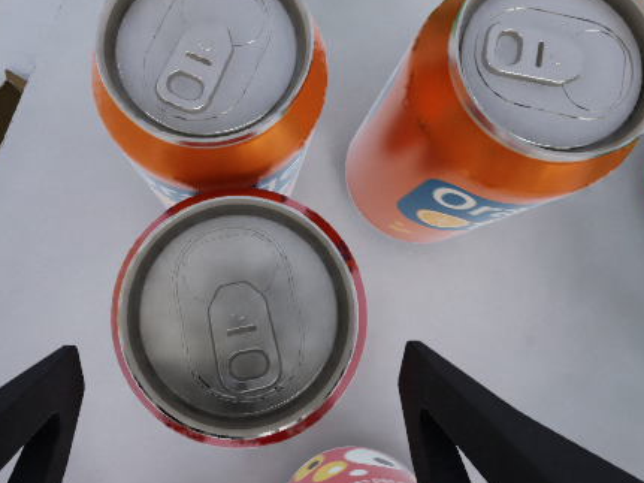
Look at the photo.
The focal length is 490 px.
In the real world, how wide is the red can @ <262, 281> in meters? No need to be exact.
0.06 m
